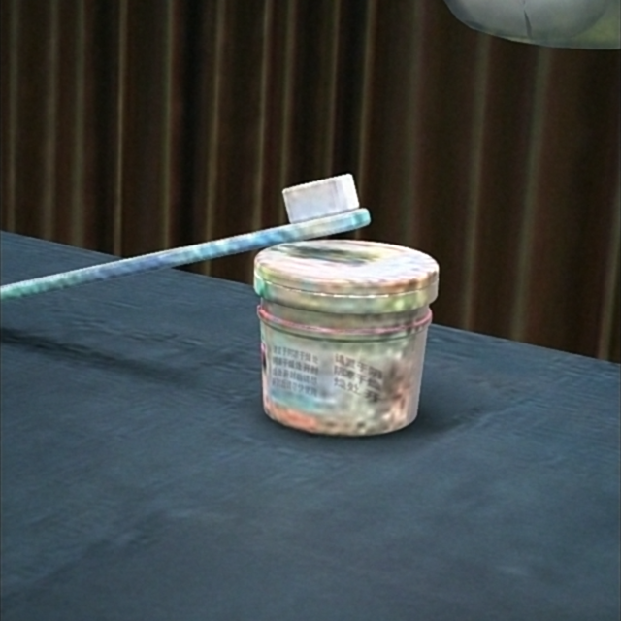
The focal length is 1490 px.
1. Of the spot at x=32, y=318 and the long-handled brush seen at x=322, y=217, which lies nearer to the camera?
The long-handled brush seen at x=322, y=217, by the look of it.
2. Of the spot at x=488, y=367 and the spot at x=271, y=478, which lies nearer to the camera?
The spot at x=271, y=478, by the look of it.
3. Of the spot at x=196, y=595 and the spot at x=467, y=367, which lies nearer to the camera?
The spot at x=196, y=595, by the look of it.
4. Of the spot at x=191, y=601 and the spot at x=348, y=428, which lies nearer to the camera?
The spot at x=191, y=601, by the look of it.
